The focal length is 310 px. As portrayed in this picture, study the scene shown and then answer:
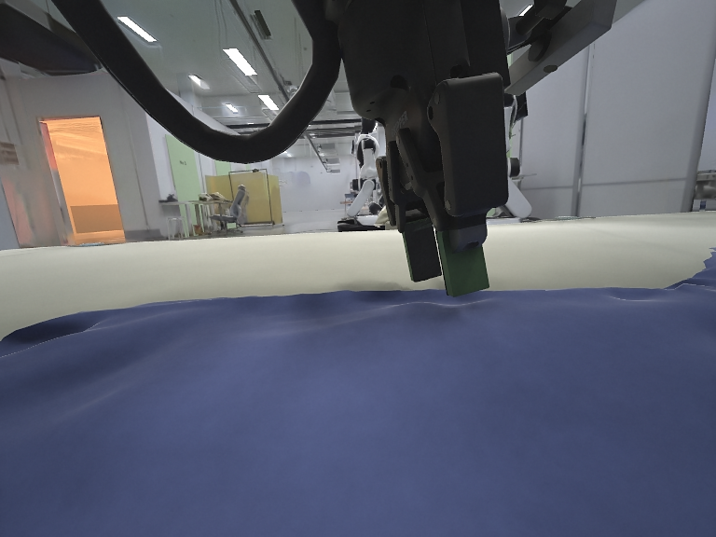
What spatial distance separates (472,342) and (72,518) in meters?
0.128

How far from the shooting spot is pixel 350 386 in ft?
0.329

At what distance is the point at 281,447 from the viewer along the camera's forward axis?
7.8 cm

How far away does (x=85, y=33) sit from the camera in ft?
0.528

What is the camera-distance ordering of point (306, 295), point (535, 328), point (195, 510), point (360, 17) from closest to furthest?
point (195, 510) < point (535, 328) < point (360, 17) < point (306, 295)

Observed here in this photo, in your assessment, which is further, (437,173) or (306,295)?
(306,295)

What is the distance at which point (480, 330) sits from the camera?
0.455 ft

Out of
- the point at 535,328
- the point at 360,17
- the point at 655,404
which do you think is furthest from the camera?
the point at 360,17

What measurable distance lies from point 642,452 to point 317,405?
0.081 metres

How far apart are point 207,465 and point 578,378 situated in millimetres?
114

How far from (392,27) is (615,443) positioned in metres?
0.193

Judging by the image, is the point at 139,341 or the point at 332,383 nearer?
the point at 332,383

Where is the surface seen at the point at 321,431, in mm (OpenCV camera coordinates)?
(-10, 42, 81)

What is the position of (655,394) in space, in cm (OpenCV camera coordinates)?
(8.9, 3.8, 9.3)

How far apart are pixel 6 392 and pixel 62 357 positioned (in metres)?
0.022

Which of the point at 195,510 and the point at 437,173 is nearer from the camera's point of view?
the point at 195,510

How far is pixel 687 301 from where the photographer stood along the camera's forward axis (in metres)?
0.166

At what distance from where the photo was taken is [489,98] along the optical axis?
0.135 meters

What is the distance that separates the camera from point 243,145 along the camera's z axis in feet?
0.747

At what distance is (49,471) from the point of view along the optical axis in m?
0.081

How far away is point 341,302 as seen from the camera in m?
0.216

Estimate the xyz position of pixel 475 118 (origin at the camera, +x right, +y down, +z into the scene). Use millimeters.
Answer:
(51, -65, 136)

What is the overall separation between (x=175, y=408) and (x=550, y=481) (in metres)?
0.101
